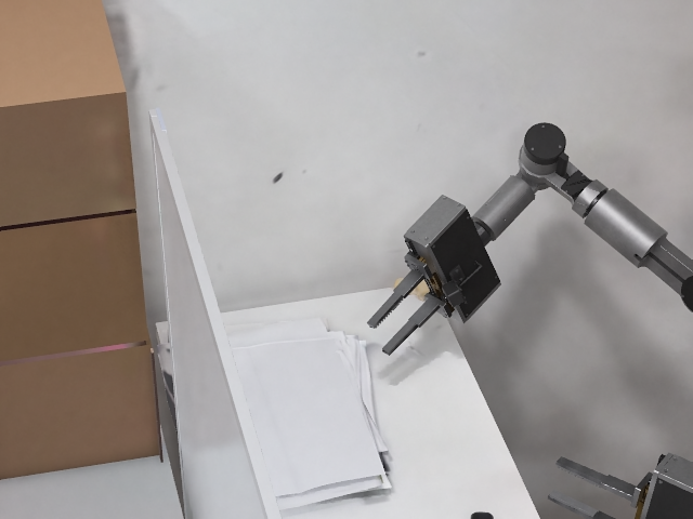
- Find the real distance, not the image one, between the white whiteboard partition @ (213,431) and the spot at pixel (131,203). (Unit: m) Roughly is fine.
= 0.4
- Tell me how far into the scene the spot at pixel (47,160) sits, measured from the camera. (Unit: m) Roughly is fine.
= 2.3
- What distance is there between the spot at pixel (41,81) and the spot at pixel (190,456)? (Unit: m) Roughly is fine.
= 0.5
- Which of the white whiteboard partition @ (213,431) and the spot at pixel (190,456) is at the greater distance from the camera?
= spot at pixel (190,456)
